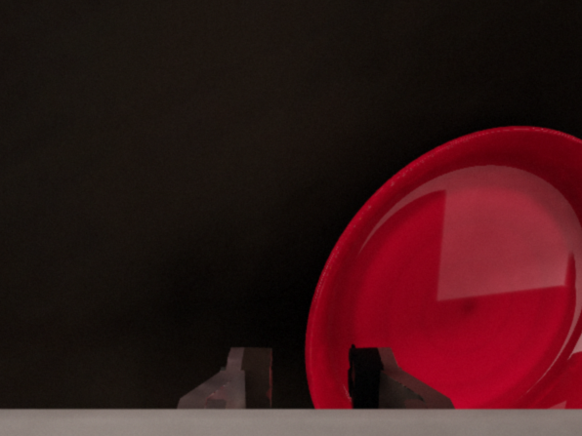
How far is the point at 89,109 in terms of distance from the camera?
18.9cm

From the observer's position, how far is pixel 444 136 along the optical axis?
9.11 inches

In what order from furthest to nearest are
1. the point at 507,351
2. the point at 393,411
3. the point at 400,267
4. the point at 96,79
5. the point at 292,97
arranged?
1. the point at 507,351
2. the point at 400,267
3. the point at 292,97
4. the point at 96,79
5. the point at 393,411

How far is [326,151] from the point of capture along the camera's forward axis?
8.58 inches

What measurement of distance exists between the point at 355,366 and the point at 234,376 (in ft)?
0.129

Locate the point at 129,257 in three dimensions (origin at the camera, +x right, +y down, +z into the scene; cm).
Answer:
(-6.6, 1.6, 20.7)

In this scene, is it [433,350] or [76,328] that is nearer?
[76,328]

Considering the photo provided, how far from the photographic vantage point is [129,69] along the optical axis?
0.189 m

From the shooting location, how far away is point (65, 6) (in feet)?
0.584

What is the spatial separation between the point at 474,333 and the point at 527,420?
0.470ft

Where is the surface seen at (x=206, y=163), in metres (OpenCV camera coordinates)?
(-0.034, -0.022, 0.205)

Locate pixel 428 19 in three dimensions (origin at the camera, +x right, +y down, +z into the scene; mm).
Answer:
(58, -84, 215)

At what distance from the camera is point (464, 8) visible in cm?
21.8

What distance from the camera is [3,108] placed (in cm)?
18.1

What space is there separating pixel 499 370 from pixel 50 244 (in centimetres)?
23.3

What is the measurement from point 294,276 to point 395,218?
0.054 meters

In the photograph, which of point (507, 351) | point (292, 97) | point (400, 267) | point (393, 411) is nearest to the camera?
point (393, 411)

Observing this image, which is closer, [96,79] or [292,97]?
[96,79]

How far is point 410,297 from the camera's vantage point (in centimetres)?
24.6

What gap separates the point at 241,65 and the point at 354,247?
0.093m

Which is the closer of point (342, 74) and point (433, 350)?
point (342, 74)

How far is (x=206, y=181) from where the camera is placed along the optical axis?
0.207 metres

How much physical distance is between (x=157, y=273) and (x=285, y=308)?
60 millimetres
